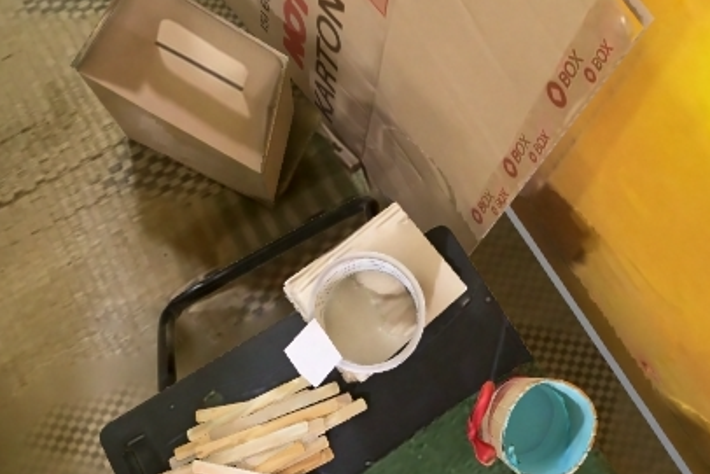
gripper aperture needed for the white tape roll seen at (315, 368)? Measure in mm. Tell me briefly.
That'd be about 94 mm.
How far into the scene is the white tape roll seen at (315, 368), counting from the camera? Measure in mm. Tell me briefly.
The depth is 490 mm.
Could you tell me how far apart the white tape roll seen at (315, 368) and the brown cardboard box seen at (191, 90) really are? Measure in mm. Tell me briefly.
Roughly 398 mm in a straight line.
